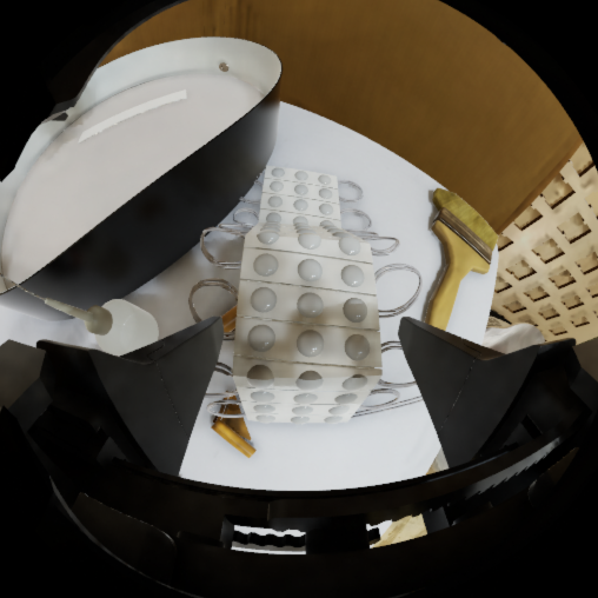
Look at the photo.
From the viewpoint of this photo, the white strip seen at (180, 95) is 10.4 in away.
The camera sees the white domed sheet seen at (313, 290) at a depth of 5.1 in.
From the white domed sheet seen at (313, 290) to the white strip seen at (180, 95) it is 16.1 in.
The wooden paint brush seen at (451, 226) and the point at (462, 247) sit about 1.0 in from each other.
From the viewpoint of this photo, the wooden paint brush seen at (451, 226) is 8.9 in away.
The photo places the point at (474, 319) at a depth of 8.4 in.
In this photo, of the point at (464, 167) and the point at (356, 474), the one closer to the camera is the point at (356, 474).
